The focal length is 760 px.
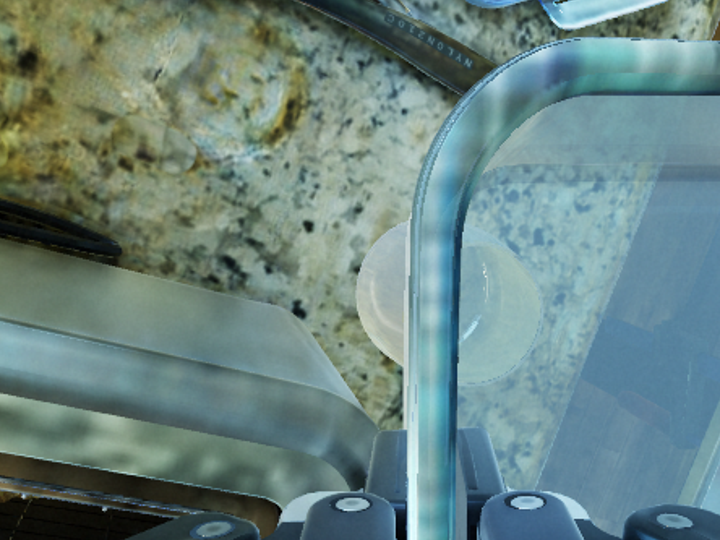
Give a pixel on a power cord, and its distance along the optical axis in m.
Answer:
(70, 240), 0.372 m

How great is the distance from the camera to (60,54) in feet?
1.257

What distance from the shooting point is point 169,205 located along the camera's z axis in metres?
0.401

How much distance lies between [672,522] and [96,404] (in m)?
0.163

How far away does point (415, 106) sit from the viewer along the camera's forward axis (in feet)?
1.378

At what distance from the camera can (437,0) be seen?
0.416 meters

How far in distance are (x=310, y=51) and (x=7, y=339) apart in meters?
0.245

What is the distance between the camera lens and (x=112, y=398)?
0.213m

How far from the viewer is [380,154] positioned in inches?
16.50

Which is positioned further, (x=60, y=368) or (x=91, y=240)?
(x=91, y=240)

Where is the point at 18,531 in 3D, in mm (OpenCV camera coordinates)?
(-124, 95, 283)

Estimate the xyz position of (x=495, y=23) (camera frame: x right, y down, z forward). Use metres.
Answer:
(0.076, -0.137, 0.423)

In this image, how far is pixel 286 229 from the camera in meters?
0.414

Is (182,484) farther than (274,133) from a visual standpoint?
No

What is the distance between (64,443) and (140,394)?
0.024 meters

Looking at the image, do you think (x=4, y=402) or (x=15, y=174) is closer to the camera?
(x=4, y=402)

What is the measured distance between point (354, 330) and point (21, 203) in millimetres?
180

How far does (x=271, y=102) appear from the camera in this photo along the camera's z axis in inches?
15.94
